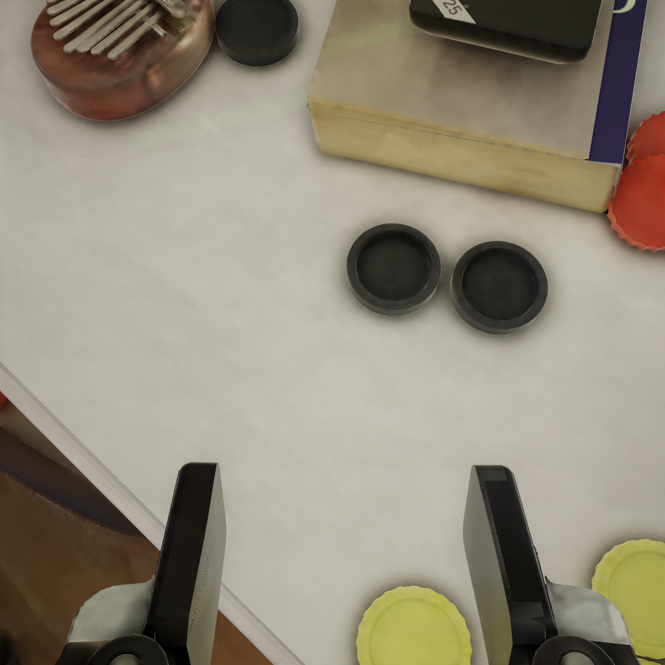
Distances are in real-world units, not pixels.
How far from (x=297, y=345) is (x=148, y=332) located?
50 mm

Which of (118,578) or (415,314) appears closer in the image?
(415,314)

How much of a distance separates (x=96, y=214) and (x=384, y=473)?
13.5cm

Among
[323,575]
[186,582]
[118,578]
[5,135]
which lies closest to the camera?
[186,582]

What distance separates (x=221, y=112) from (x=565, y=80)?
0.12 metres

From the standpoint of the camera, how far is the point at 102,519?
0.60m

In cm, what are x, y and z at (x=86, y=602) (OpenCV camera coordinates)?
(-4.0, 4.4, 11.7)

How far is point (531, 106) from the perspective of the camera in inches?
9.28

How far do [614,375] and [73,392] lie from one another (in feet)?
0.58

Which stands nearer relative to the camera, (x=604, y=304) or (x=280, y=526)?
(x=280, y=526)

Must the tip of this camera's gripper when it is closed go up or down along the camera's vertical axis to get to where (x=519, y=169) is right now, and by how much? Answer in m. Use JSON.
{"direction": "up", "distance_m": 0.087}

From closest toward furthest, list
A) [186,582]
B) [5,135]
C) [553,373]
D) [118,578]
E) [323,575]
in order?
[186,582], [323,575], [553,373], [5,135], [118,578]

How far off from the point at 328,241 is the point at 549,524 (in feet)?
0.39

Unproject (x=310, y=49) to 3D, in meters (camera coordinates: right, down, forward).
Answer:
(-0.009, -0.109, 0.279)

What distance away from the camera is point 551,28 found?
0.22 meters

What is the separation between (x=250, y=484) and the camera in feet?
0.74

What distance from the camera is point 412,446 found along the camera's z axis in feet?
0.75

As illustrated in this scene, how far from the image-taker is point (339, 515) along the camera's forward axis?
8.75 inches

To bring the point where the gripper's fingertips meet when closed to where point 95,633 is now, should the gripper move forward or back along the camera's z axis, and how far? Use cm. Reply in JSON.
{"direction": "back", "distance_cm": 3.6}

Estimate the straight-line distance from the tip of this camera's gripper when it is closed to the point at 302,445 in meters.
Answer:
0.08

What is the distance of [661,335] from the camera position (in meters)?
0.24

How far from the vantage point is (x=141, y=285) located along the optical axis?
0.25 meters

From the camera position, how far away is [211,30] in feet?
0.90

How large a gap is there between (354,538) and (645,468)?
0.09 m

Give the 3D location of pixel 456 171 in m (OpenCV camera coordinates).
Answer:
(0.043, -0.056, 0.253)

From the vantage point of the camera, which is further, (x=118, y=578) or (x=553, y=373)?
(x=118, y=578)

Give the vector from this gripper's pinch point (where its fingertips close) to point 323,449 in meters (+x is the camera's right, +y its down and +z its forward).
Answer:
(-0.005, 0.004, 0.080)
